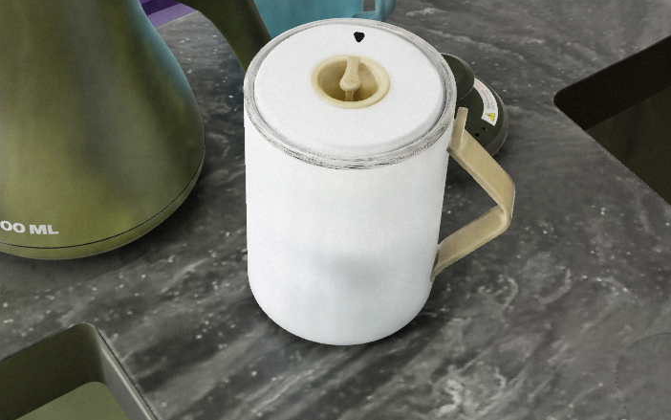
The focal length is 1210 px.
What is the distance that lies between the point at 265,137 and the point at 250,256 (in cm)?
9.7

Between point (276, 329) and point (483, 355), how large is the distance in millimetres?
102

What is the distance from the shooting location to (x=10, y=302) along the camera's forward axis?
23.63 inches

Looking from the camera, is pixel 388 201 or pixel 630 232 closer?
pixel 388 201

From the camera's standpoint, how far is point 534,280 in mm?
620

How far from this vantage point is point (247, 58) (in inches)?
22.99

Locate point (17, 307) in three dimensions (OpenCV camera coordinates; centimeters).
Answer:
(-16.0, 4.9, 59.8)

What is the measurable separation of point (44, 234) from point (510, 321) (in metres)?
0.236

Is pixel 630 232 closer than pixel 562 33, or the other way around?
pixel 630 232

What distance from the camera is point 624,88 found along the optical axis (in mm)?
762

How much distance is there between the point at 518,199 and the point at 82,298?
0.238 m

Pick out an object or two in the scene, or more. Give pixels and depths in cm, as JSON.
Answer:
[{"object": "white lidded container", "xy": [369, 225], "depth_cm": 52.2}, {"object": "kettle", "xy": [85, 131], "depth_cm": 57.2}]

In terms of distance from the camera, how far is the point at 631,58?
2.436 ft

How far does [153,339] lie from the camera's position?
58.8cm

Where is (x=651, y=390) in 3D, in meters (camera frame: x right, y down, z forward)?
(0.149, 0.086, 0.577)

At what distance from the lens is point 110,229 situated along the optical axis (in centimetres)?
60.0

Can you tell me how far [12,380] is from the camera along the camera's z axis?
1.944 feet

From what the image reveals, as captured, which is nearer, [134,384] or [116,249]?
[134,384]
